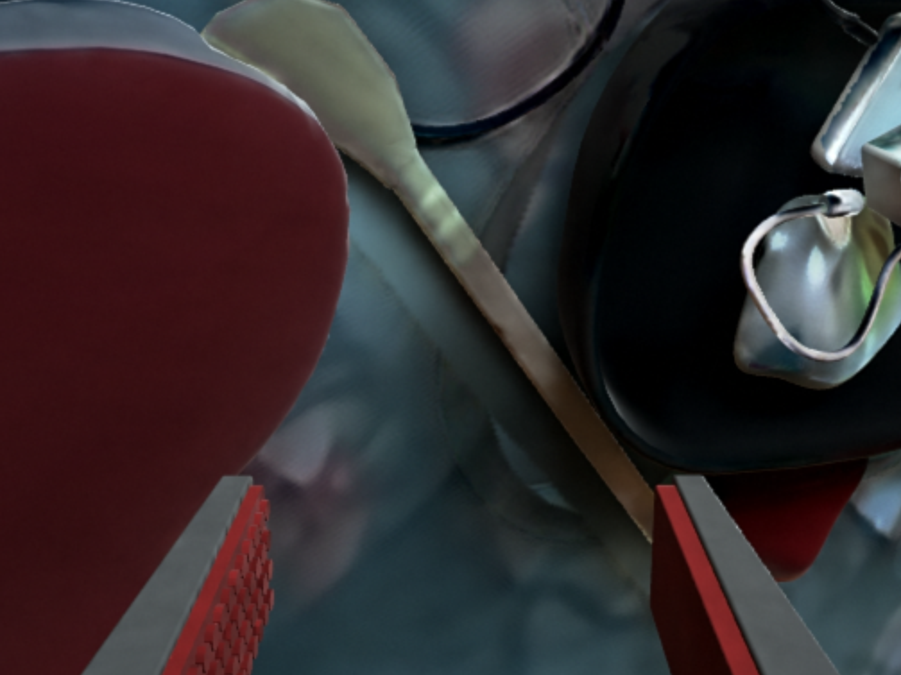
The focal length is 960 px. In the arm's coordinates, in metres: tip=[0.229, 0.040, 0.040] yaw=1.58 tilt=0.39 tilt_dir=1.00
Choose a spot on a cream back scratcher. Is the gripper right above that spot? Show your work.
Cream back scratcher: at (283, 42)
Where the gripper would land: (310, 221)
Gap right in the picture ~ 0.006 m (as if seen from straight overhead; perspective puts the point's pixel left of the landing spot)
Gap up in the picture ~ 0.035 m
Picture right, in the arm's axes = (cos(yaw), sin(yaw)) = (cos(1.58), sin(1.58)) = (-0.009, 1.000)
Picture up, in the arm's axes = (-sin(yaw), cos(yaw)) = (-1.000, -0.009)
Move = gap right * picture right + gap up * picture up = 0.006 * (-0.009, 1.000) + 0.035 * (-1.000, -0.009) = (-0.035, 0.006) m
Goal = tip + move = (0.229, 0.040) + (-0.035, 0.006) = (0.194, 0.046) m
Length of the move = sqrt((-0.035)**2 + 0.006**2) = 0.036 m
Lined up (within 0.02 m)? 0.036 >= 0.02, so no
